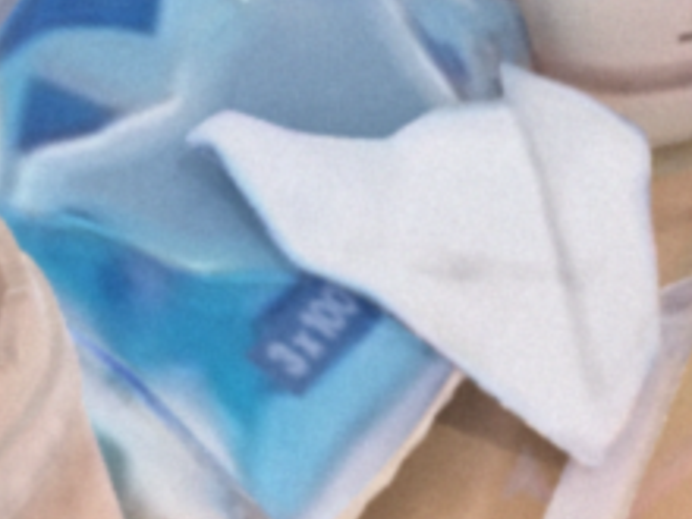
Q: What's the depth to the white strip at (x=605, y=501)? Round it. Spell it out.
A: twenty-four centimetres
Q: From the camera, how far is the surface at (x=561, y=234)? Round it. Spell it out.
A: twenty-six centimetres
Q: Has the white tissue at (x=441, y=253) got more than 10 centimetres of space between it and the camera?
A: yep
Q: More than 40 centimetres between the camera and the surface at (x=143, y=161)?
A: nope
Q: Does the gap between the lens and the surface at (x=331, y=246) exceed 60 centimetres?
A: nope
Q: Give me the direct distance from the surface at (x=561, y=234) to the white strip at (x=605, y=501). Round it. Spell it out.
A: five centimetres
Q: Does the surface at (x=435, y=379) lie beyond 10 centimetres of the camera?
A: yep
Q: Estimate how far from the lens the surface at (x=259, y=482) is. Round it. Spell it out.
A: twenty-one centimetres
